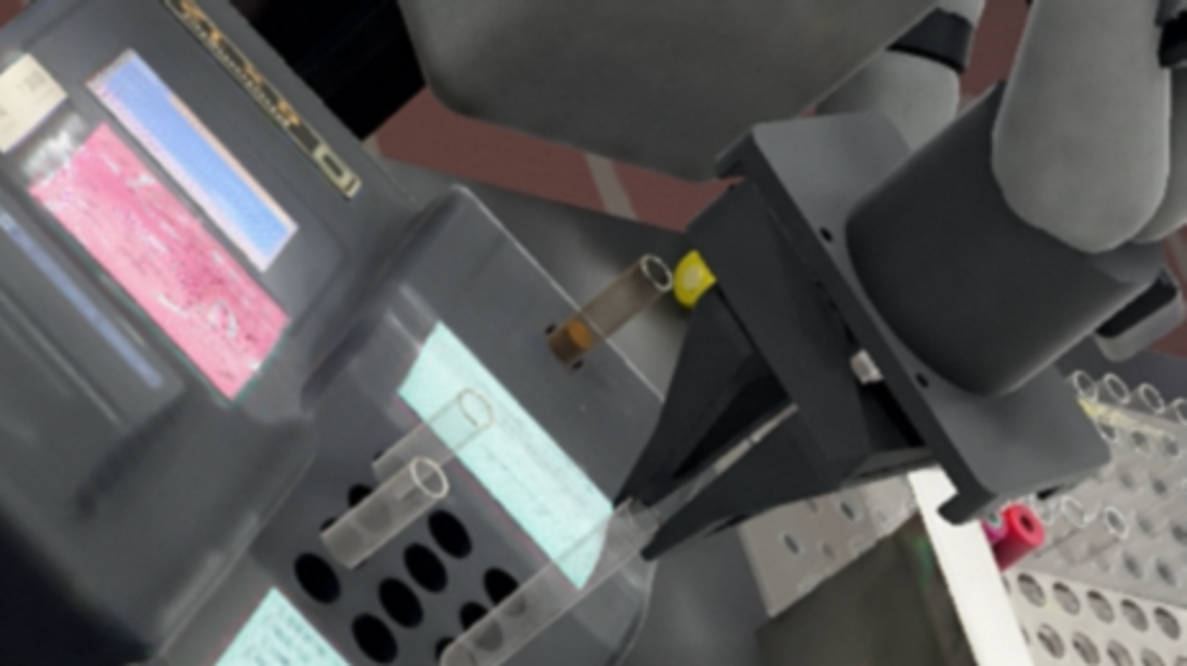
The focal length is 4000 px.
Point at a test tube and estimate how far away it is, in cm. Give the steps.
Pixel: (596, 318)
Edge pixels: (553, 355), (664, 266)
Size in the image = √((664 - 553)² + (355 - 266)²) = 142 px
Actual size ≈ 4.2 cm
Depth = focal length · actual size / size in the image = 4000 · 4.2 / 142 = 118.3 cm
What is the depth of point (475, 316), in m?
1.133
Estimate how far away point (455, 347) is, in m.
1.107
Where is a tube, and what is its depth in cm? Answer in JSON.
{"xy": [531, 610], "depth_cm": 98.0}
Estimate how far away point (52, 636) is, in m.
0.924
